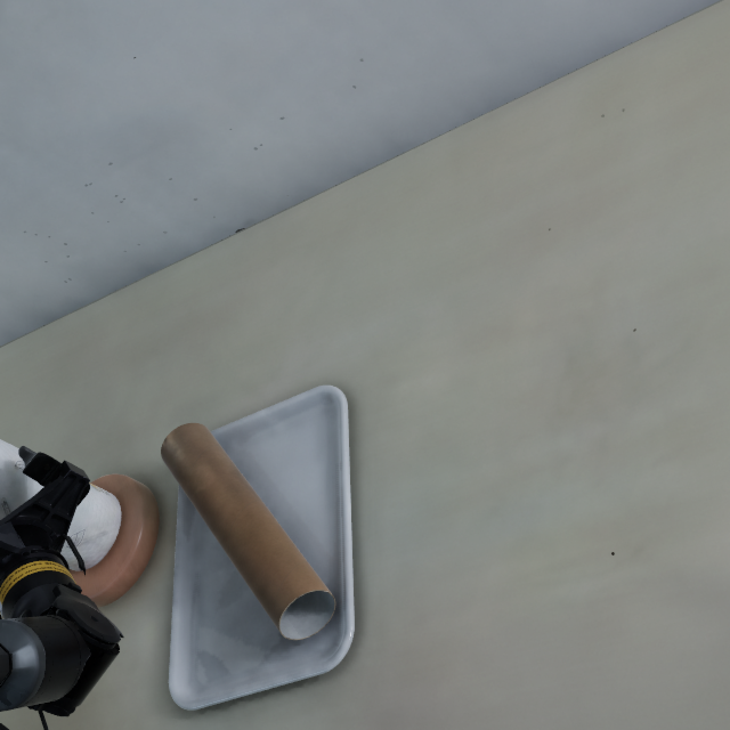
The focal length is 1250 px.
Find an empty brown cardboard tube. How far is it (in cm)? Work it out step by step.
Pixel: (291, 574)
Edge pixels: (222, 548), (270, 512)
Apparent size = sqrt((270 - 222)^2 + (548 - 512)^2) = 60 px
Actual size ≈ 5.0 cm
Depth = focal length * actual size / apparent size = 1250 * 5.0 / 60 = 104.2 cm
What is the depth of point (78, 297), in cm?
140.3
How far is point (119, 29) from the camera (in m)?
1.068
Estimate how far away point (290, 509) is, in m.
1.077
